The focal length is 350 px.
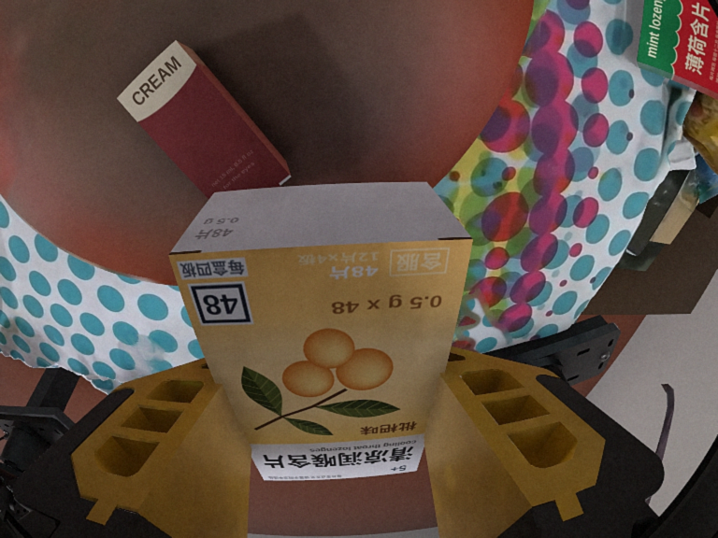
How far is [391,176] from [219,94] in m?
0.080

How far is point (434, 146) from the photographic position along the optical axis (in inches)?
5.63

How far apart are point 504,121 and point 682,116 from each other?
0.469 ft

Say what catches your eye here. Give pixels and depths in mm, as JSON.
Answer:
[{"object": "yellow medicine box", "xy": [327, 337], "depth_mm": 64}, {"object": "dark red small box", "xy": [153, 99], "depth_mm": 90}, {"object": "dotted cloth", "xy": [674, 94], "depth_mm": 145}]

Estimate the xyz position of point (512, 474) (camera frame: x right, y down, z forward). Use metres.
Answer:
(0.022, 0.029, 0.040)

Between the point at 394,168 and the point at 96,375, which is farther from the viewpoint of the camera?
the point at 96,375

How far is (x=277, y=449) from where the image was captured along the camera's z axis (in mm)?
86

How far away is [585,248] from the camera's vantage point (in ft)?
0.745

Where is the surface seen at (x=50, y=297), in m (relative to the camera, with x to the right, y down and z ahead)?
(-0.251, 0.023, 0.207)

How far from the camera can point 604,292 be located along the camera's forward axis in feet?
1.371

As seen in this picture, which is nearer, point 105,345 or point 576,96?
point 576,96

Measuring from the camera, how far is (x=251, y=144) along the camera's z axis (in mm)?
107

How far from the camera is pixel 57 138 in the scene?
113 millimetres

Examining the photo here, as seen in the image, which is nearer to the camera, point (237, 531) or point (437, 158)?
point (237, 531)

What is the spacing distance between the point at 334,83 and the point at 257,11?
0.043 metres

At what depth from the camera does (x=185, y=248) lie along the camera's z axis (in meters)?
0.054

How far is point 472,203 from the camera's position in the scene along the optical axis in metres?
0.200

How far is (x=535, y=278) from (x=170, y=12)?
0.888ft
